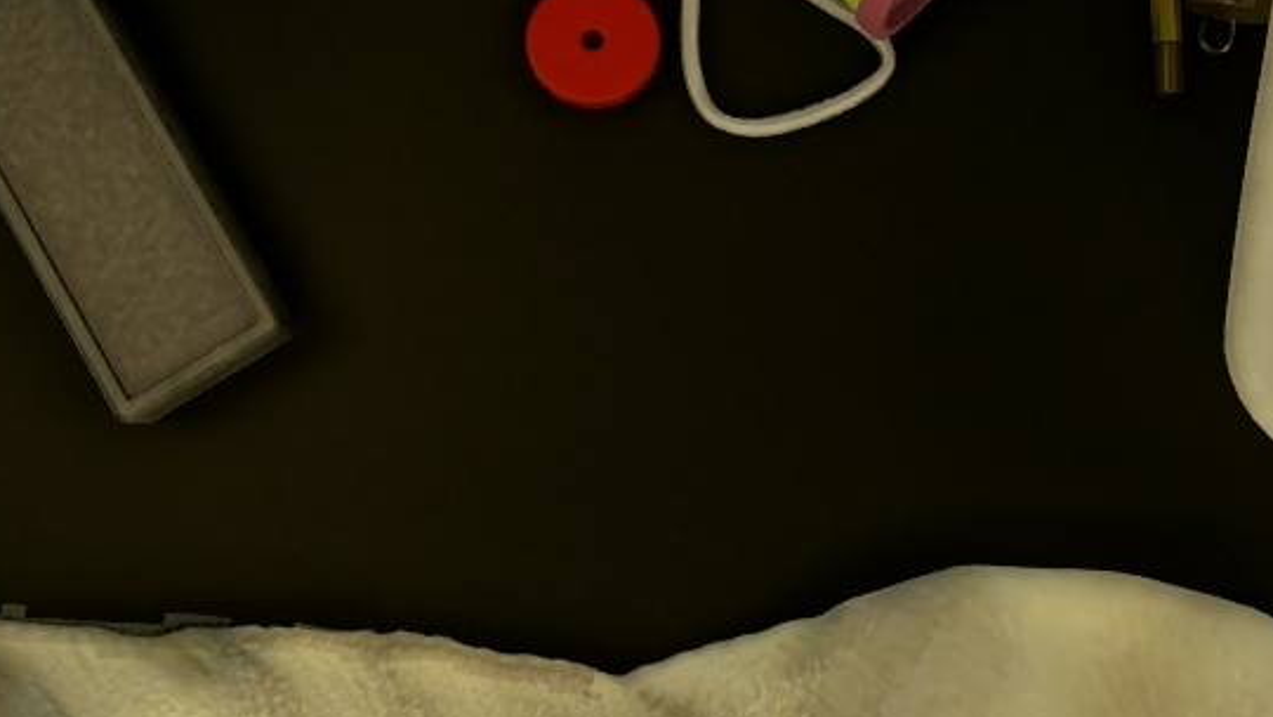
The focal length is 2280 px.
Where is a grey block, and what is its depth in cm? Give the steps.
Pixel: (166, 218)
Opposite edges: (9, 223), (183, 123)
Span in the image = √((183 − 9)² + (223 − 123)²) = 201 px
Actual span ≈ 5.2 cm
Depth = focal length × actual span / span in the image = 2280 × 5.2 / 201 = 59.0 cm
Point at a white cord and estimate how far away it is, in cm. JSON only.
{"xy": [760, 126], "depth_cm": 60.4}
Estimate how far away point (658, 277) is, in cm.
60.6
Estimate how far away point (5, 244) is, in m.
0.620
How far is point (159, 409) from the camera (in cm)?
59.0
